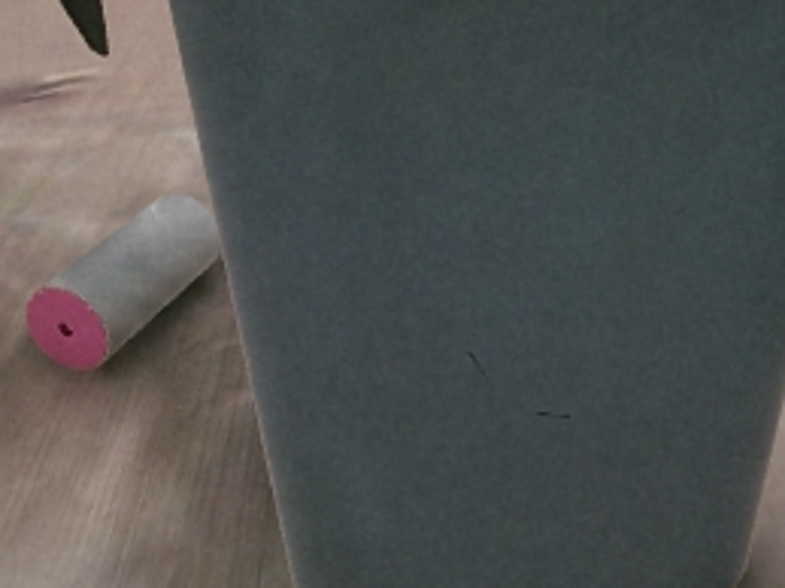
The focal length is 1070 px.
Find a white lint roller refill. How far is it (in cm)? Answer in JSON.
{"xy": [98, 313], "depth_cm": 46.0}
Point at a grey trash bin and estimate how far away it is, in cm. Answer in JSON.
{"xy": [462, 98], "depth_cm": 23.1}
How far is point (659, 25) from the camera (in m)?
0.237
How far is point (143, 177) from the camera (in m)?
0.670
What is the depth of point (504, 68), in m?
0.231
